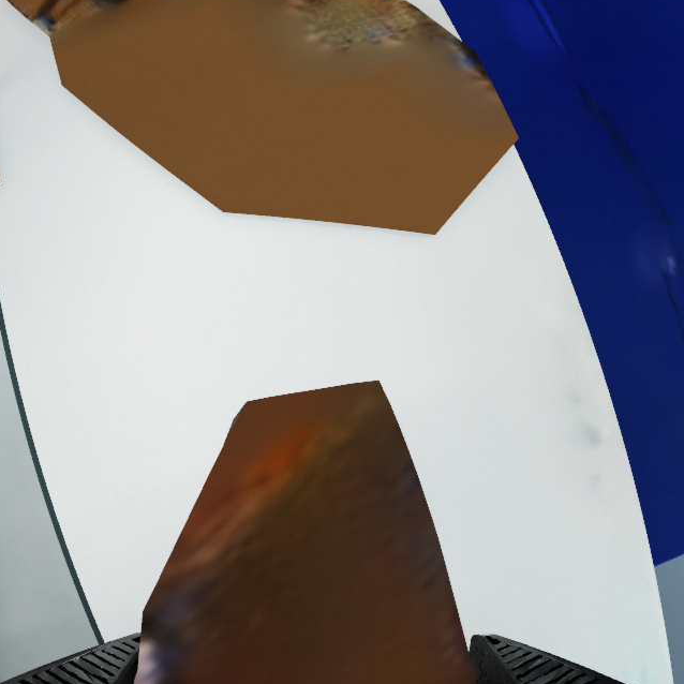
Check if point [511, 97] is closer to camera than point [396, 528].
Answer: No.
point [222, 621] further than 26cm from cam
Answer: No.
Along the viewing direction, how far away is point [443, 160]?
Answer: 21.5cm.
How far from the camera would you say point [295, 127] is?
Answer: 21.2cm.
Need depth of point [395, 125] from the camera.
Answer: 21.3cm.
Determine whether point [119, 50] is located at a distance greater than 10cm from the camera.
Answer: Yes.
